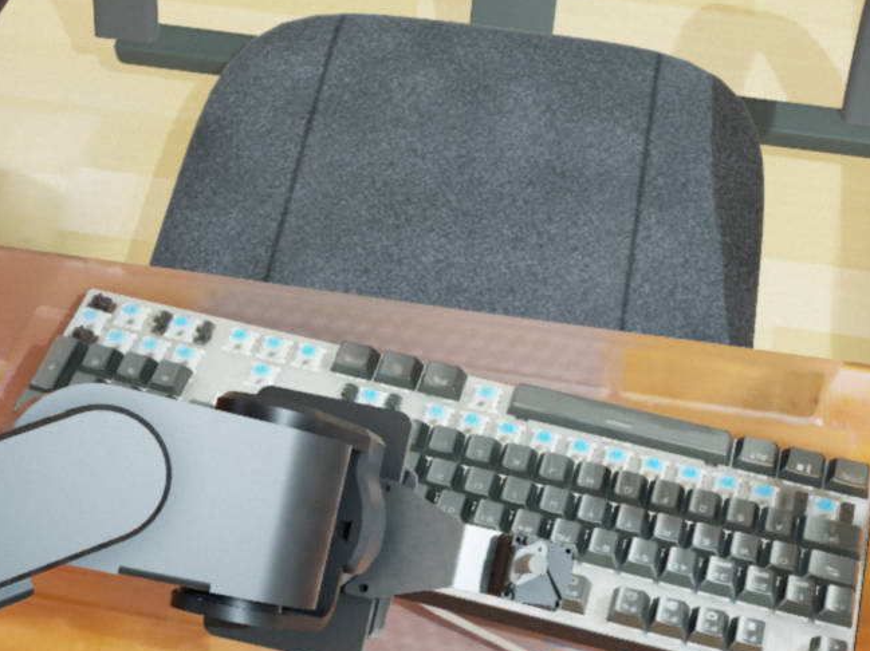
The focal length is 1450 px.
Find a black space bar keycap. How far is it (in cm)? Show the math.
Position in the image: (523, 397)
Opposite edges: (510, 397), (732, 449)
Size in pixels = √((732 − 510)² + (449 − 397)²) = 228 px
True size ≈ 11.8 cm
Depth = focal length × true size / size in pixels = 1450 × 11.8 / 228 = 75.0 cm
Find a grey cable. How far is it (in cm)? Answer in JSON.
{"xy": [515, 648], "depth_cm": 71.5}
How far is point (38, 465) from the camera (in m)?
0.431
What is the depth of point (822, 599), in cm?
69.8
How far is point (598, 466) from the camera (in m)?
0.735
